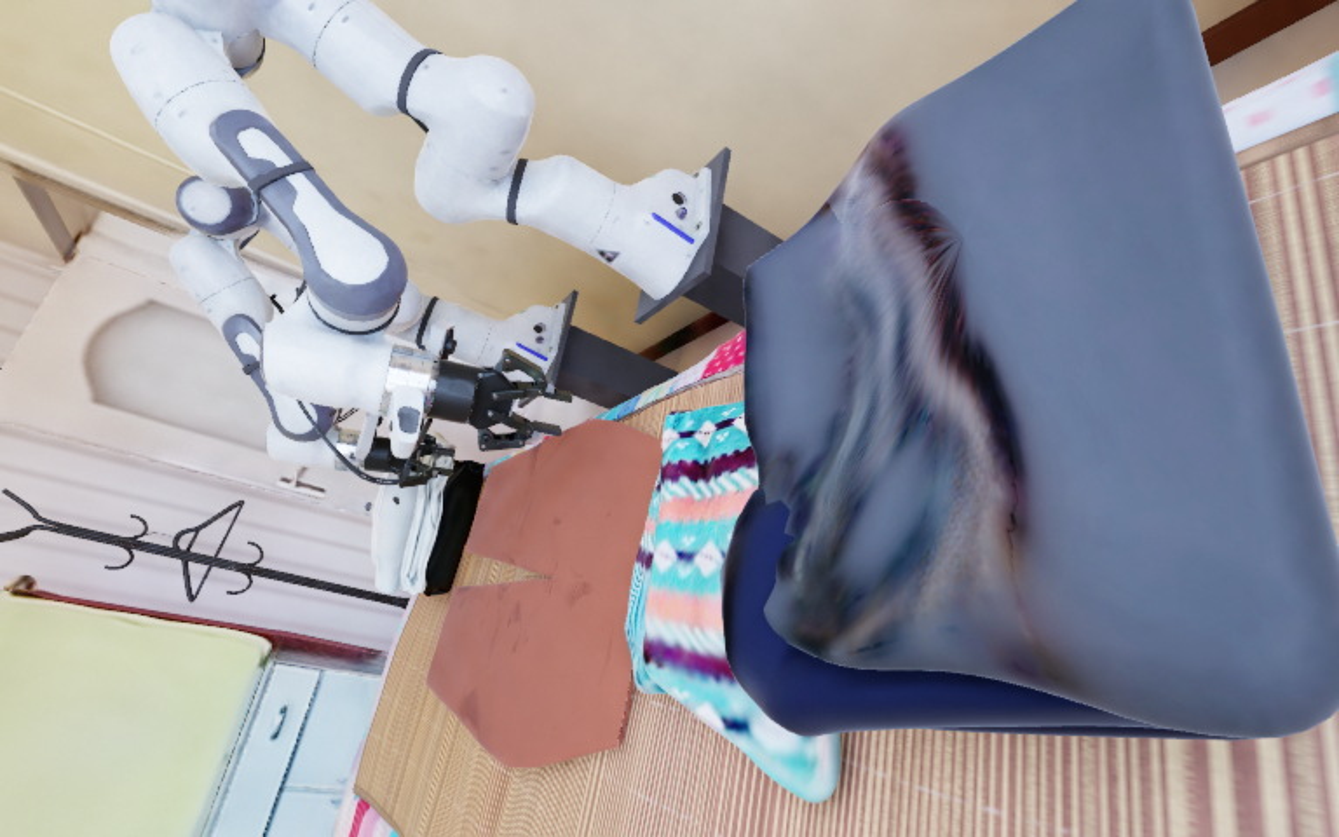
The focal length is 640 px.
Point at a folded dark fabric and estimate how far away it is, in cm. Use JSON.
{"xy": [1132, 412], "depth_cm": 20.4}
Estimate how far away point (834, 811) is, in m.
0.450
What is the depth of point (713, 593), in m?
0.549
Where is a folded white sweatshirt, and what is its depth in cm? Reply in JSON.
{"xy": [393, 544], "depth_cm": 146.6}
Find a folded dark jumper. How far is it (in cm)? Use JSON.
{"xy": [792, 684], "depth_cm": 34.1}
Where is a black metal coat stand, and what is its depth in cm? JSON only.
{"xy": [128, 544], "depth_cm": 227.5}
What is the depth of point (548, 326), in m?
1.442
